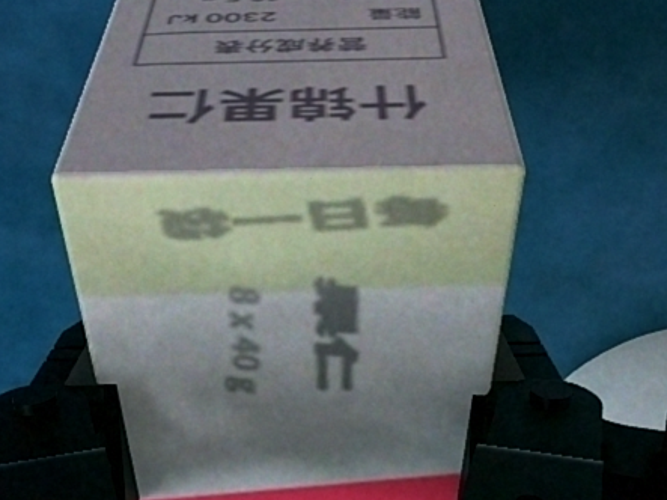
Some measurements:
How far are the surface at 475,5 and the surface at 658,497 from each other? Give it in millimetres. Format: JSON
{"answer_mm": 66}
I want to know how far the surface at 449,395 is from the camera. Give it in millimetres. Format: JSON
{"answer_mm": 124}
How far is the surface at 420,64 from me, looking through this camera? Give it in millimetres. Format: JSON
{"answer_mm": 119}
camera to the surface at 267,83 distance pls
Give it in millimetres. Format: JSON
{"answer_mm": 116}
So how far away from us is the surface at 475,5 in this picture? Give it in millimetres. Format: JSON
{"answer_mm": 130}
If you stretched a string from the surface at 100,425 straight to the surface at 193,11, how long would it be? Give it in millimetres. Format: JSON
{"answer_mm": 55}
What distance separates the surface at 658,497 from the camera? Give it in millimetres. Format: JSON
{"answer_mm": 109}
